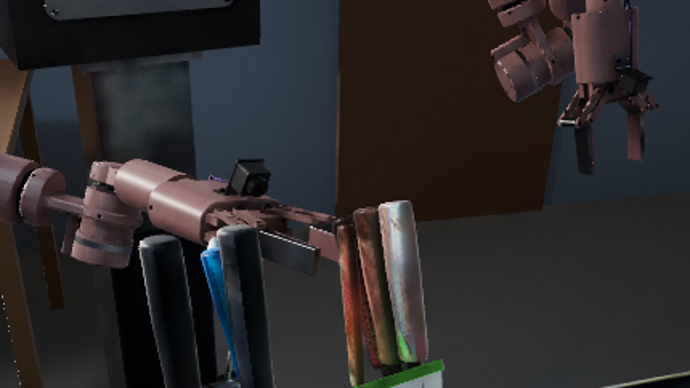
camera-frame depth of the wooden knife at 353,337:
54.3 centimeters
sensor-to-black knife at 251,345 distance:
46.4 centimeters
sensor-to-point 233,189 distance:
68.8 centimeters
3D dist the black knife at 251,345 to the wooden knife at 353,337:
10.0 centimeters
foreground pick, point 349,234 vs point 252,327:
point 252,327
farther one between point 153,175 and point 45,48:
point 45,48
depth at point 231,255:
45.8 centimeters
